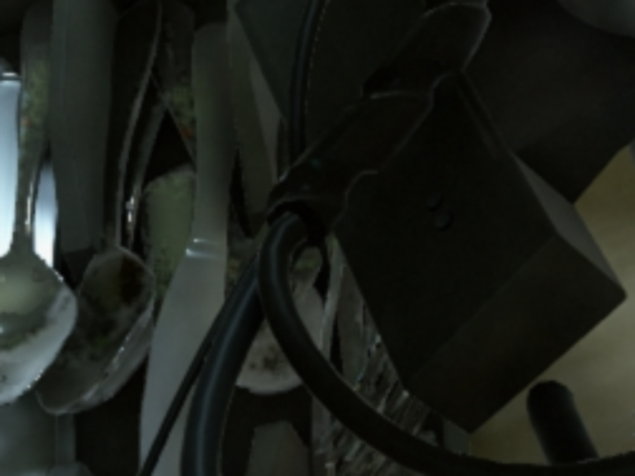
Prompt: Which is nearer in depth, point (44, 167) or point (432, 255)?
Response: It looks like point (432, 255) is nearer.

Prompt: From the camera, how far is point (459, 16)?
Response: 356 mm from the camera.

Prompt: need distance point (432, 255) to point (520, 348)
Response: Somewhere around 23 mm.

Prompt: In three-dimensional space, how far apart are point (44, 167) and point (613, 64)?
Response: Estimated: 356 mm.

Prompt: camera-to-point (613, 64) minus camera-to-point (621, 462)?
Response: Around 64 mm, I think.

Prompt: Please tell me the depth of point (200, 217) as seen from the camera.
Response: 646 mm, roughly.

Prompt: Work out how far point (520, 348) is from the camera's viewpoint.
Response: The camera is 341 mm from point (520, 348).

